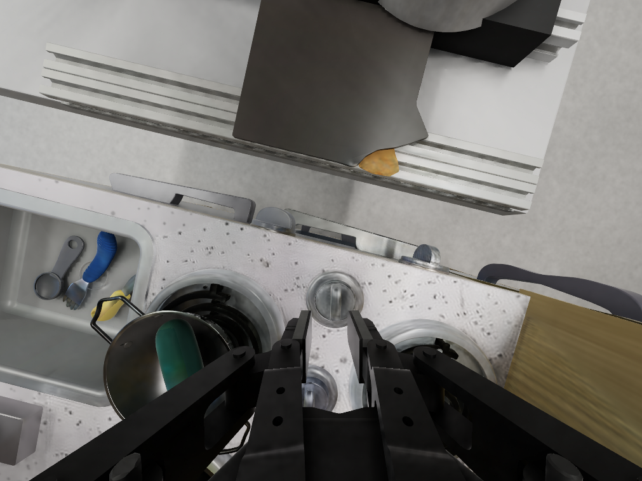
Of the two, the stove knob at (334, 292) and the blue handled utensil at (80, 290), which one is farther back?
From the camera's viewpoint, the farther of the stove knob at (334, 292) and the blue handled utensil at (80, 290) is the blue handled utensil.
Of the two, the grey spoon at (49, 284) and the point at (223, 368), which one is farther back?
From the camera's viewpoint, the farther of the grey spoon at (49, 284) and the point at (223, 368) is the grey spoon at (49, 284).
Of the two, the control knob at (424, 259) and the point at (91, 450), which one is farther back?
From the camera's viewpoint, the farther of the control knob at (424, 259) and the point at (91, 450) is the control knob at (424, 259).
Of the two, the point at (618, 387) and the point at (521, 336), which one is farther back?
From the camera's viewpoint, the farther of the point at (618, 387) and the point at (521, 336) is the point at (521, 336).
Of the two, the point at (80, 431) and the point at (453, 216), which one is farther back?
From the camera's viewpoint, the farther of the point at (80, 431) and the point at (453, 216) is the point at (453, 216).
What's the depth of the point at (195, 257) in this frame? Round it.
The range from the camera to the point at (195, 257) is 7 in.
